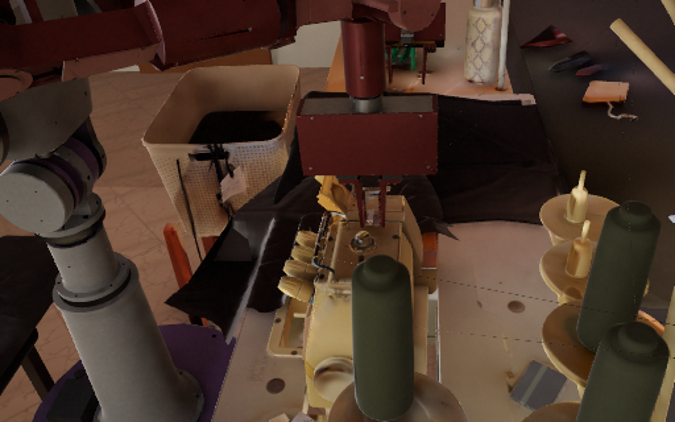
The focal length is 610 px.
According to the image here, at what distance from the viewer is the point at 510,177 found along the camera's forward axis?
1228 mm

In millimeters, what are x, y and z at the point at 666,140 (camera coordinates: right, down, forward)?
(738, -158, 1370)

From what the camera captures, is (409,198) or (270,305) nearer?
(270,305)

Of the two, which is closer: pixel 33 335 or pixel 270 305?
pixel 270 305

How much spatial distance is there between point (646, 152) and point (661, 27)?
789mm

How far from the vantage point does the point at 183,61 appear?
489 mm

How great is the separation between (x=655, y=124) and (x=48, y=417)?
1.559 metres

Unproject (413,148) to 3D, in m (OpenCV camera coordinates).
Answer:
(0.088, -0.072, 0.707)

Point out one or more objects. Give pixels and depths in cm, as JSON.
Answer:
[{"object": "small dark grey card", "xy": [530, 385], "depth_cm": 83.3}, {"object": "dark grey pointed scrap", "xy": [586, 57], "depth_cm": 171.3}, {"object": "dark green thread cone", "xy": [373, 282], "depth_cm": 46.7}, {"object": "peach rectangular block", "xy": [604, 98], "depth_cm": 149.2}]

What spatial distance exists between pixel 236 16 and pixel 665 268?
88.4 centimetres

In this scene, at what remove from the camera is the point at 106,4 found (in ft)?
3.685

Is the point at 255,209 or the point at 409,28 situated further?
the point at 255,209

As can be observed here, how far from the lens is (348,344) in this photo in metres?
0.732

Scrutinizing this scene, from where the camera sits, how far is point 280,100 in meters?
1.833

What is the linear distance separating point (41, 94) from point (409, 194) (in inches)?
25.84

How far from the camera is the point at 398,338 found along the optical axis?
19.23 inches

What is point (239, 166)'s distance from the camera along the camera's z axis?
143.8 cm

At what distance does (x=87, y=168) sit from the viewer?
1.032 m
